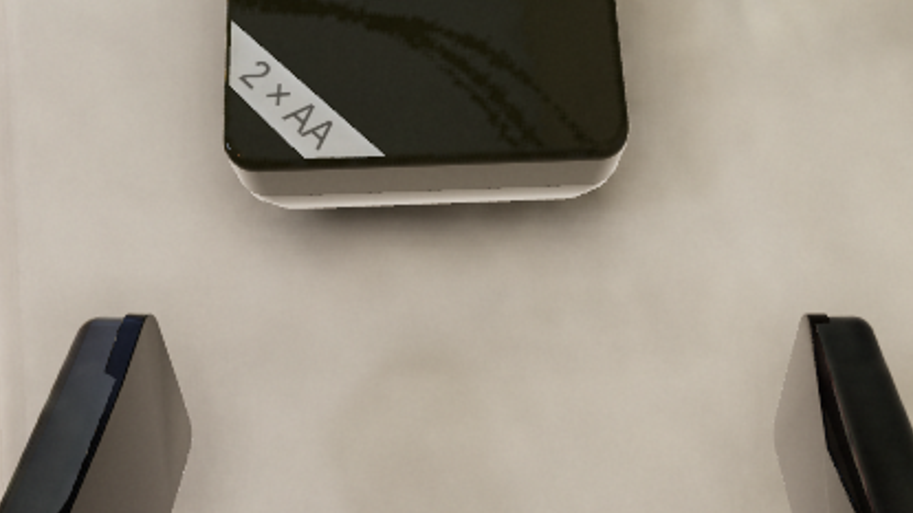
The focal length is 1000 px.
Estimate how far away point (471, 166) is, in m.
0.13
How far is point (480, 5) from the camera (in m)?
0.14
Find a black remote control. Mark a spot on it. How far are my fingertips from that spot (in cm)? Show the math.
Where the fingertips would meet: at (480, 325), depth ≈ 11.9 cm
Black remote control: at (456, 49), depth ≈ 13.6 cm
Ahead = object depth − fingertip depth = 13.6 − 11.9 = 1.7 cm
Right of the fingertips ≈ -0.4 cm
Down from the fingertips ≈ -3.6 cm
Straight-line distance = √(ahead² + right² + down²) = √(1.7² + (-0.4)² + (-3.6)²) = 4.0 cm
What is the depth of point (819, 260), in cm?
15.7
